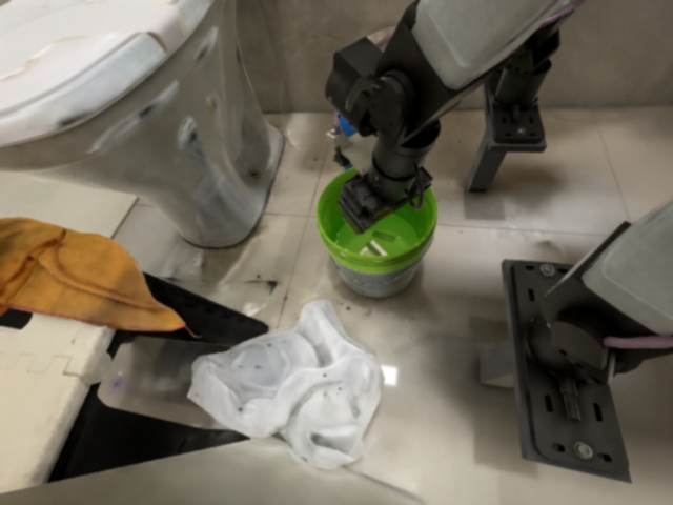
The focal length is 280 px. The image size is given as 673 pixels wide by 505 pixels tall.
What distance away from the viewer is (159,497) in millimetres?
187

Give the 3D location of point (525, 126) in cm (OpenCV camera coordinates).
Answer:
(30.4, -20.2, 44.4)

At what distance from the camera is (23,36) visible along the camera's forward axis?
345 mm

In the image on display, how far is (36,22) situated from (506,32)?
56.9cm

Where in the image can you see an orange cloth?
(83, 291)

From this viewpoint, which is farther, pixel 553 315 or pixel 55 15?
pixel 55 15

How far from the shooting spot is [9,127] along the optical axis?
257 millimetres

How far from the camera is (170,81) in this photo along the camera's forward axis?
0.34 metres

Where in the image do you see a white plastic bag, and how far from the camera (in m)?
(320, 407), 0.358 m

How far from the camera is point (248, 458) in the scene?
0.32 meters

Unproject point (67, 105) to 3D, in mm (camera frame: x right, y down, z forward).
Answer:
(-254, -139, 261)

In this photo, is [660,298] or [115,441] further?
[115,441]

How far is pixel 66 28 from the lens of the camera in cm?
33.6

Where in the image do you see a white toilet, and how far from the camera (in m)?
[142,147], 0.357 m

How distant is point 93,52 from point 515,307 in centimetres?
53.6

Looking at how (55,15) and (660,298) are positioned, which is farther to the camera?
(55,15)

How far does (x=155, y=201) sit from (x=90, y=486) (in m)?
0.48

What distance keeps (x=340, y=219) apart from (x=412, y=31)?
39.7 centimetres

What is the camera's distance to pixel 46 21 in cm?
36.2

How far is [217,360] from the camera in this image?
1.238ft
